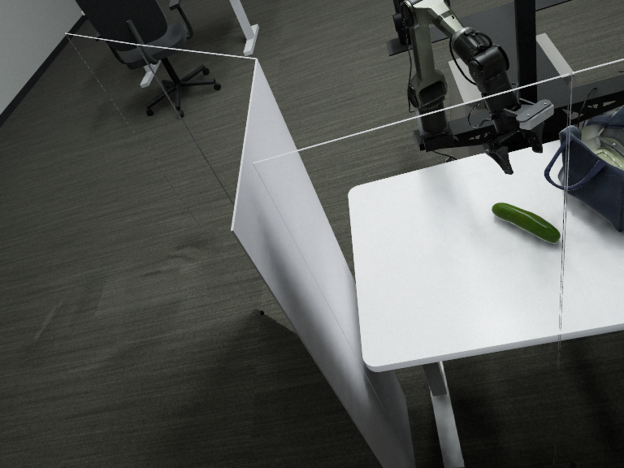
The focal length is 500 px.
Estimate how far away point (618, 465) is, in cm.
145.1
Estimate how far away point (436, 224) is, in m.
1.291
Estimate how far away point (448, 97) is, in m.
2.913
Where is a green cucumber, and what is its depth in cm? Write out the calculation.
Pixel: (540, 226)
Opposite edges: (494, 204), (560, 237)
Size in pixels = sqrt((560 - 494)^2 + (237 - 204)^2) = 74 px
Real size ≈ 17.0 cm
Depth = focal length * real size / size in pixels = 500 * 17.0 / 74 = 114.9 cm
